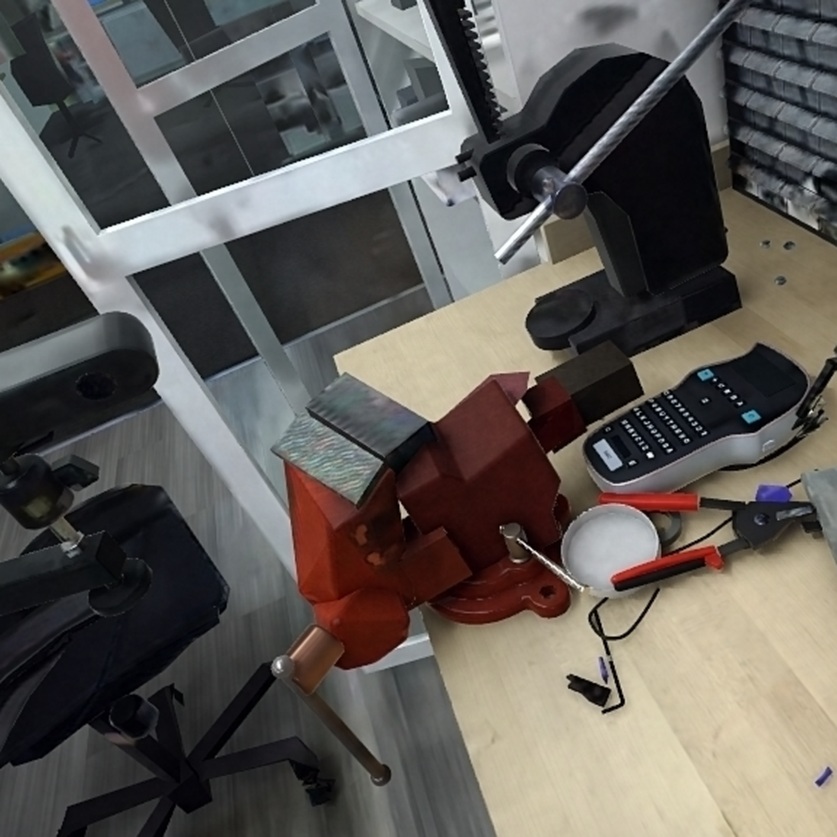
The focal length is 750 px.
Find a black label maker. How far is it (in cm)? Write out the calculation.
Location: (720, 419)
Edge pixels: (590, 474), (810, 378)
Apparent size = √((810 − 590)² + (474 − 378)²) = 240 px
True size ≈ 20.8 cm
Depth = focal length × true size ÷ apparent size = 750 × 20.8 ÷ 240 = 65.0 cm
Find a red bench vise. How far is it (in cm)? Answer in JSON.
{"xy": [343, 542], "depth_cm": 53.9}
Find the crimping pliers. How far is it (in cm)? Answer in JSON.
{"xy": [762, 526], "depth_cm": 58.5}
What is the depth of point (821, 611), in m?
0.541
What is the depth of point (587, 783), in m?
0.498
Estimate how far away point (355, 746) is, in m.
0.591
